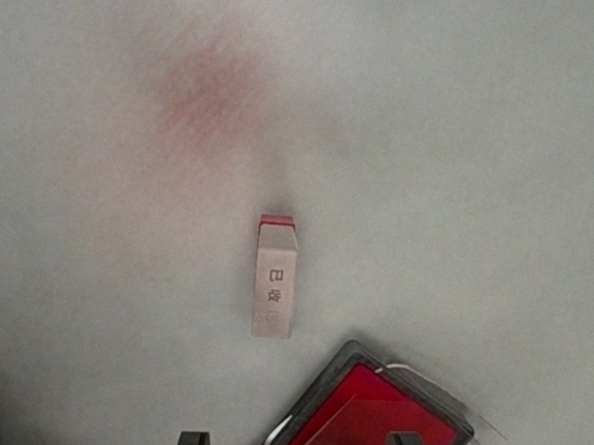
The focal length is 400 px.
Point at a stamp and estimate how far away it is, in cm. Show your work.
Location: (277, 278)
Edge pixels: (254, 275), (296, 278)
Apparent size = sqrt((296 - 254)^2 + (278 - 275)^2) = 42 px
Real size ≈ 1.5 cm
Distance = focal length * real size / apparent size = 400 * 1.5 / 42 = 14.3 cm
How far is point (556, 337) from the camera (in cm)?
21.5
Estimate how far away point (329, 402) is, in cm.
21.0
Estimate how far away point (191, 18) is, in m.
0.190
